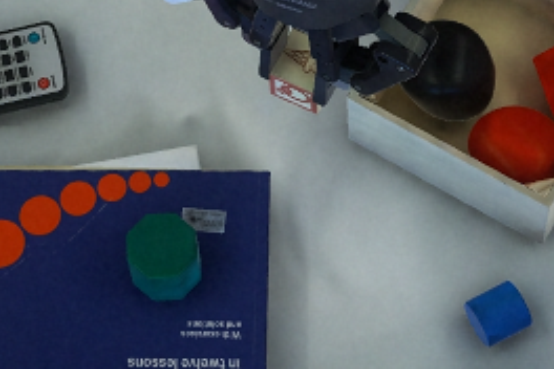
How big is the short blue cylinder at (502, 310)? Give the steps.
True size ≈ 3.2 cm
Edge pixels: (473, 326), (524, 299)
Size in the image = √((524 - 473)² + (326 - 299)²) = 58 px
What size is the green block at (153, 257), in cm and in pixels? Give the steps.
True size ≈ 3.9 cm
Edge pixels: (128, 260), (199, 253)
Size in the image = √((199 - 128)² + (260 - 253)²) = 71 px
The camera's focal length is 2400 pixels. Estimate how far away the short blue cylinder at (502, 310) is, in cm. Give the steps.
Distance = focal length × true size / size in the image = 2400 × 3.2 / 58 = 132.4 cm
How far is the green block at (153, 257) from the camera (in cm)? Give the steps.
Distance = focal length × true size / size in the image = 2400 × 3.9 / 71 = 131.8 cm
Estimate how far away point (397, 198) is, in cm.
141.3
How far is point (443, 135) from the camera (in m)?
1.425
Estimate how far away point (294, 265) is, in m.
1.400
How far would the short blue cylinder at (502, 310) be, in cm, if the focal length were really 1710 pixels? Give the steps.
Distance = focal length × true size / size in the image = 1710 × 3.2 / 58 = 94.3 cm
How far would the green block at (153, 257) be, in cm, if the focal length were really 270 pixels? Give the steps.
Distance = focal length × true size / size in the image = 270 × 3.9 / 71 = 14.8 cm
